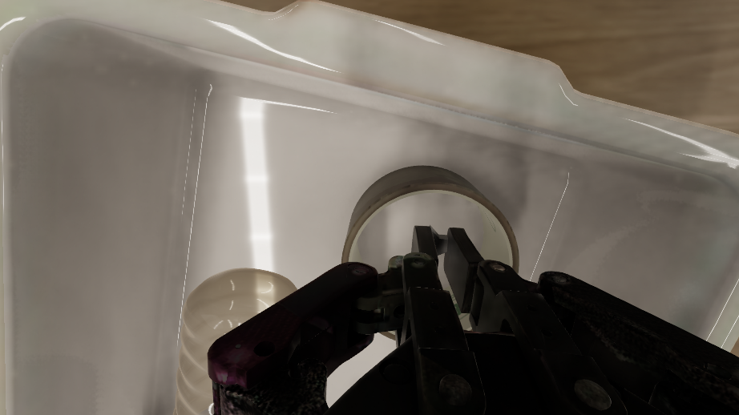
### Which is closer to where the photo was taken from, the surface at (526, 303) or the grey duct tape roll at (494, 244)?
The surface at (526, 303)

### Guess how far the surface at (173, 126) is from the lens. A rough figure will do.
20 centimetres

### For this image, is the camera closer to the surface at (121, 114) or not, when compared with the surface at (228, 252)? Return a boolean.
True

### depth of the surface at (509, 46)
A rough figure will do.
19 centimetres

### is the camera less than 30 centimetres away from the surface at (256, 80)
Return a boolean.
True

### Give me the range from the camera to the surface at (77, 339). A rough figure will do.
17 centimetres

